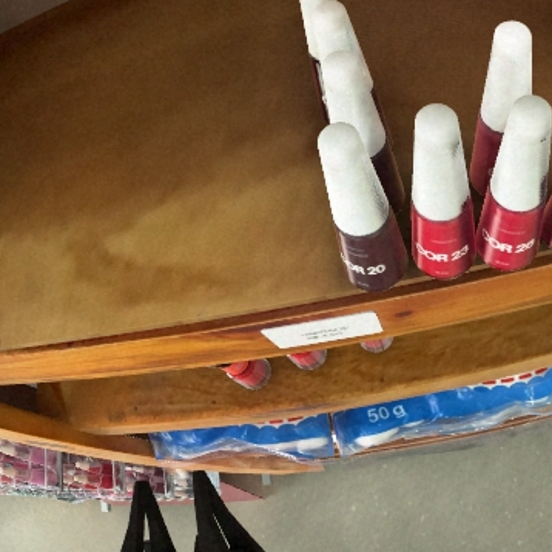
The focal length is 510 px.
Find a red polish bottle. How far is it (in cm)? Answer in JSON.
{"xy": [521, 202], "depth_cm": 15.6}
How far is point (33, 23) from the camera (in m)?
0.379
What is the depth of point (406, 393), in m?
0.411
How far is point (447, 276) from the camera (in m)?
0.195
